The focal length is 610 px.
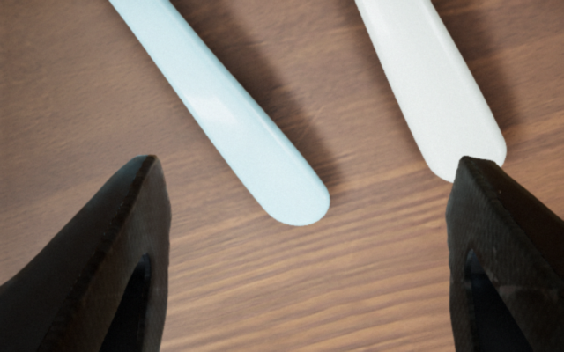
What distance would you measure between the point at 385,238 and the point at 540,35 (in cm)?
8.2

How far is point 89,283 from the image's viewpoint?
0.062m

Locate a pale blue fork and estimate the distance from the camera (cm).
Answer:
(275, 154), 17.3 cm

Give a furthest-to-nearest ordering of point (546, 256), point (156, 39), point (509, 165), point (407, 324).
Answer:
1. point (407, 324)
2. point (509, 165)
3. point (156, 39)
4. point (546, 256)

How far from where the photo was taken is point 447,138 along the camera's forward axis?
0.538 ft

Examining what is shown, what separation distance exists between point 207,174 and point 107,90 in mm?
40

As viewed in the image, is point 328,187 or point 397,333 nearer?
point 328,187

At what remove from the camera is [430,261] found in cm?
21.0

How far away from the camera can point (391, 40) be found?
145mm

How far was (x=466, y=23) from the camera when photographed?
15.2 cm

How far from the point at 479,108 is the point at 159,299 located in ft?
0.331

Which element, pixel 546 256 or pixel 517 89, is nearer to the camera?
pixel 546 256

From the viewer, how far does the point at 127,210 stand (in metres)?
0.076

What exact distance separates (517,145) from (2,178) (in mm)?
164

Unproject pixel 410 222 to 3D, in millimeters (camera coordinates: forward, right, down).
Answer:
(199, 42, 15)

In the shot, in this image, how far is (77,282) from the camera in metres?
0.061

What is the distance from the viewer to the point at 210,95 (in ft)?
0.525

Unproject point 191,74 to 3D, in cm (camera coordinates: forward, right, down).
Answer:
(15.6, -2.3, -2.6)
